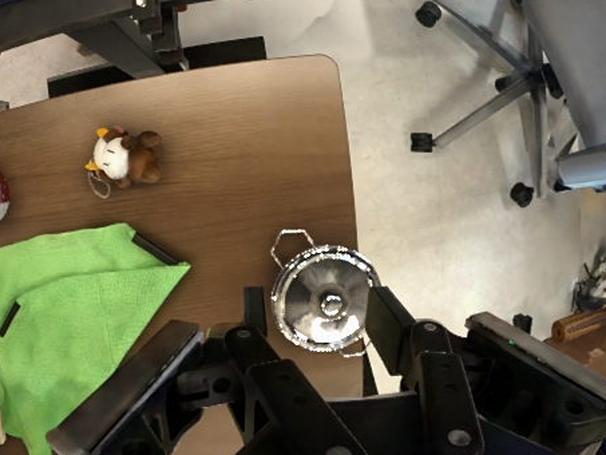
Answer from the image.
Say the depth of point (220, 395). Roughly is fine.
Point (220, 395) is at a depth of 4 inches.

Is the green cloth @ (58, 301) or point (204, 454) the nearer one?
Depth-wise, of the green cloth @ (58, 301) and point (204, 454), the nearer is the green cloth @ (58, 301).

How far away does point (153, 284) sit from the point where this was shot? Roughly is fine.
Point (153, 284) sits 14 inches from the camera.

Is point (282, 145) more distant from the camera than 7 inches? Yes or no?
yes

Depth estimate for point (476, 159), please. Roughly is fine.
Point (476, 159) has a depth from the camera of 45 inches.

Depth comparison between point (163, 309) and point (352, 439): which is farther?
Comparing point (352, 439) and point (163, 309), the more distant object is point (163, 309).

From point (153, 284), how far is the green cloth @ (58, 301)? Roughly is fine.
Measured in 3D, the distance from point (153, 284) to the green cloth @ (58, 301) is 4 inches.

